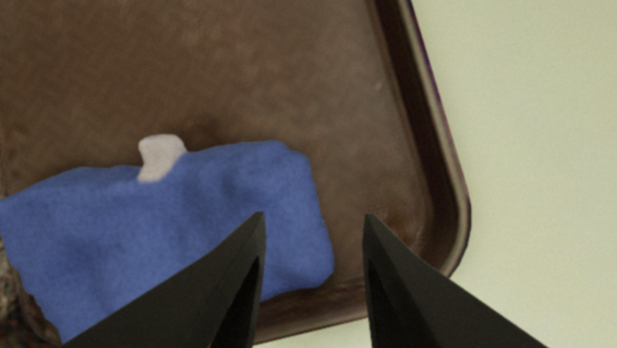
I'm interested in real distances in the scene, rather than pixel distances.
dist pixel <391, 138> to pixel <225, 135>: 11.1 centimetres
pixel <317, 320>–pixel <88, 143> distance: 19.4 centimetres
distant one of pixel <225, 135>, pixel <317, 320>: Pixel <225, 135>
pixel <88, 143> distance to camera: 23.8 centimetres
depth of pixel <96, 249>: 21.5 centimetres
